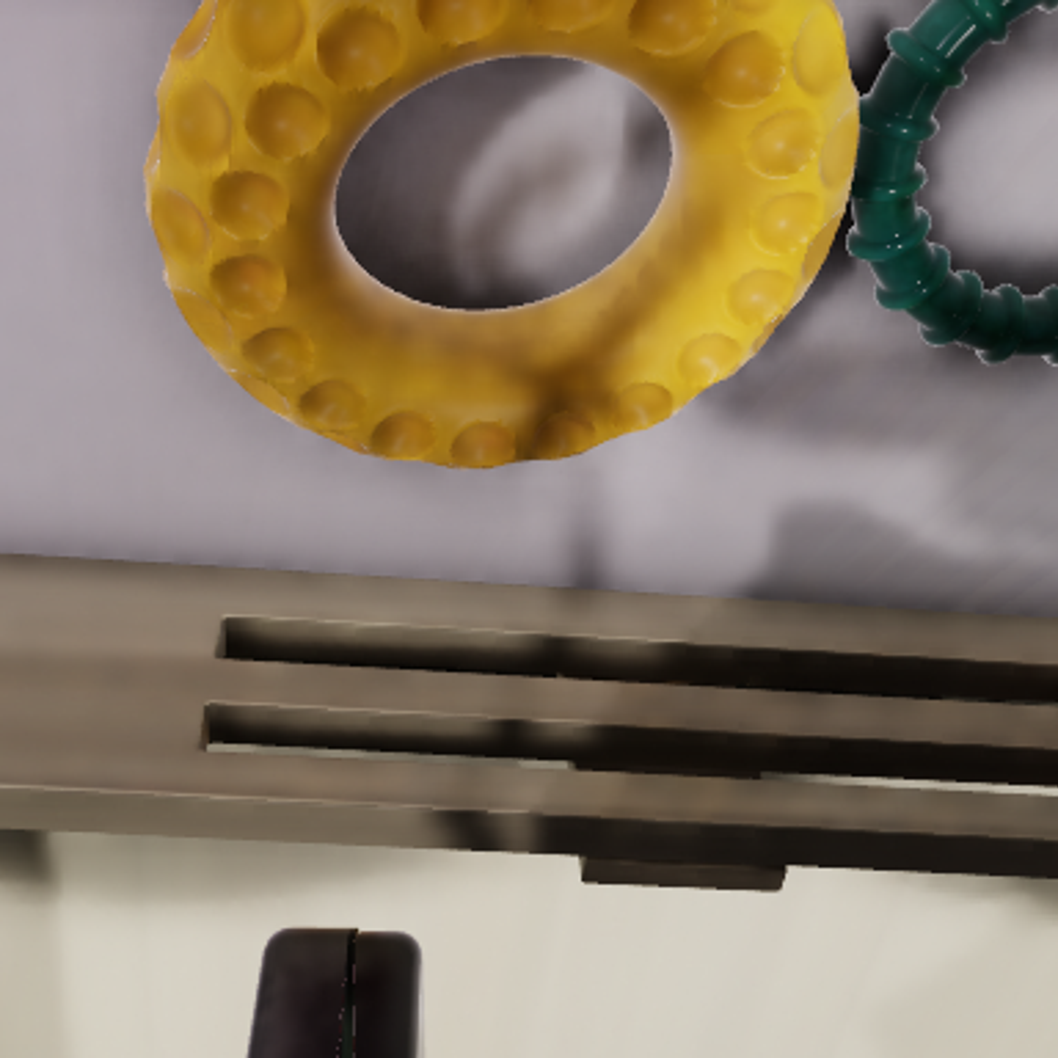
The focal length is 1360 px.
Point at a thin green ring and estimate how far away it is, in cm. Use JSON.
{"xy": [1004, 334], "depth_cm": 19.6}
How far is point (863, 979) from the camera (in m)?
0.295
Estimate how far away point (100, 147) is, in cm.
18.9
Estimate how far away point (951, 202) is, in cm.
19.6
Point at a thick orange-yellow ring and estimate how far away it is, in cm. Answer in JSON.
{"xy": [356, 367], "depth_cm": 17.7}
